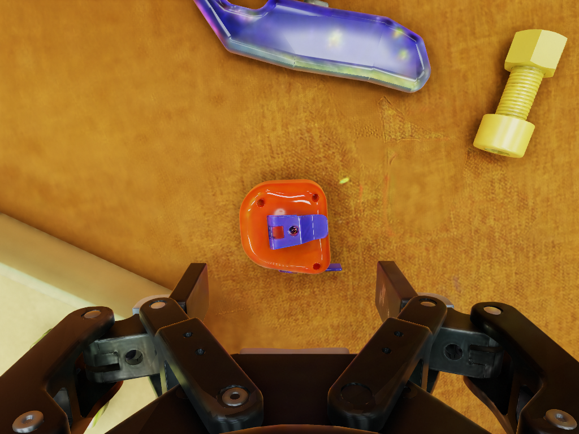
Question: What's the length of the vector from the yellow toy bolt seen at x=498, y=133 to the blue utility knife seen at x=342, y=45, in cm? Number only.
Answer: 10.0

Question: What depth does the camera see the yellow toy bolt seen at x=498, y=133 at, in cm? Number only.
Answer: 22.2

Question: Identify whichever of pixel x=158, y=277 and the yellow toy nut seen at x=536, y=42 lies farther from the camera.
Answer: pixel x=158, y=277

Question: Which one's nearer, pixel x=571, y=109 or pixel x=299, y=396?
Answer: pixel x=299, y=396

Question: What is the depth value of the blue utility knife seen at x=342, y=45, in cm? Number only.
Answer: 21.9

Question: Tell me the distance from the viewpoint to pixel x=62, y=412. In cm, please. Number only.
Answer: 8.2

